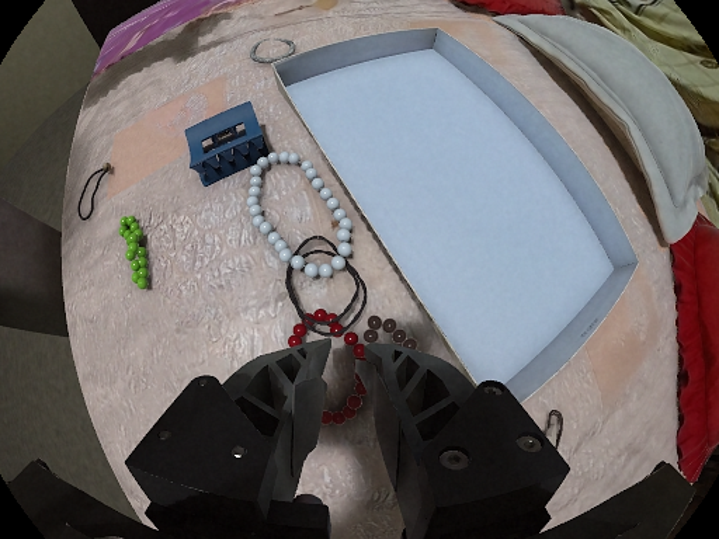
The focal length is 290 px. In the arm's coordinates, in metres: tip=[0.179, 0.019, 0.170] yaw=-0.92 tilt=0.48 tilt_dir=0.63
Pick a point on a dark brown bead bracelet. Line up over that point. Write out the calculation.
Dark brown bead bracelet: at (372, 320)
Spot straight below the gripper: (347, 353)
Error right in the picture ≈ 0.016 m
Error up in the picture ≈ 0.021 m
Picture right, in the arm's axes = (cos(yaw), sin(yaw)) = (cos(-0.92), sin(-0.92)) = (0.606, -0.796)
Picture up, in the arm's axes = (-sin(yaw), cos(yaw)) = (0.796, 0.606)
Move = error right × picture right + error up × picture up = 0.016 × (0.606, -0.796) + 0.021 × (0.796, 0.606) = (0.026, 0.000) m
Goal = tip + move = (0.179, 0.019) + (0.026, 0.000) = (0.205, 0.019) m
Length of the move = √(0.026² + 0.000²) = 0.026 m
Lined up before the move (within 0.02 m)? 0.026 ≥ 0.02, so no
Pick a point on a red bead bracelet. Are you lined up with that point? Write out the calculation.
Red bead bracelet: at (351, 403)
Spot straight below the gripper: (347, 353)
Error right in the picture ≈ 0.003 m
Error up in the picture ≈ -0.032 m
Picture right, in the arm's axes = (cos(yaw), sin(yaw)) = (cos(-0.92), sin(-0.92)) = (0.606, -0.796)
Picture up, in the arm's axes = (-sin(yaw), cos(yaw)) = (0.796, 0.606)
Move = error right × picture right + error up × picture up = 0.003 × (0.606, -0.796) + (-0.032) × (0.796, 0.606) = (-0.024, -0.022) m
Goal = tip + move = (0.179, 0.019) + (-0.024, -0.022) = (0.155, -0.003) m
Length of the move = √((-0.024)² + (-0.022)²) = 0.033 m
Lined up (within 0.02 m)? 0.033 ≥ 0.02, so no
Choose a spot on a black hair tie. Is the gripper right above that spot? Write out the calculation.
Black hair tie: at (302, 316)
Spot straight below the gripper: (347, 353)
Error right in the picture ≈ -0.030 m
Error up in the picture ≈ 0.023 m
Picture right, in the arm's axes = (cos(yaw), sin(yaw)) = (cos(-0.92), sin(-0.92)) = (0.606, -0.796)
Picture up, in the arm's axes = (-sin(yaw), cos(yaw)) = (0.796, 0.606)
Move = error right × picture right + error up × picture up = -0.030 × (0.606, -0.796) + 0.023 × (0.796, 0.606) = (0.000, 0.038) m
Goal = tip + move = (0.179, 0.019) + (0.000, 0.038) = (0.179, 0.057) m
Length of the move = √(0.000² + 0.038²) = 0.038 m
Lined up (within 0.02 m)? 0.038 ≥ 0.02, so no
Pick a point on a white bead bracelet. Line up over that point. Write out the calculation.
White bead bracelet: at (343, 247)
Spot straight below the gripper: (347, 353)
Error right in the picture ≈ -0.004 m
Error up in the picture ≈ 0.070 m
Picture right, in the arm's axes = (cos(yaw), sin(yaw)) = (cos(-0.92), sin(-0.92)) = (0.606, -0.796)
Picture up, in the arm's axes = (-sin(yaw), cos(yaw)) = (0.796, 0.606)
Move = error right × picture right + error up × picture up = -0.004 × (0.606, -0.796) + 0.070 × (0.796, 0.606) = (0.053, 0.046) m
Goal = tip + move = (0.179, 0.019) + (0.053, 0.046) = (0.232, 0.065) m
Length of the move = √(0.053² + 0.046²) = 0.070 m
Lined up before the move (within 0.02 m)? 0.070 ≥ 0.02, so no
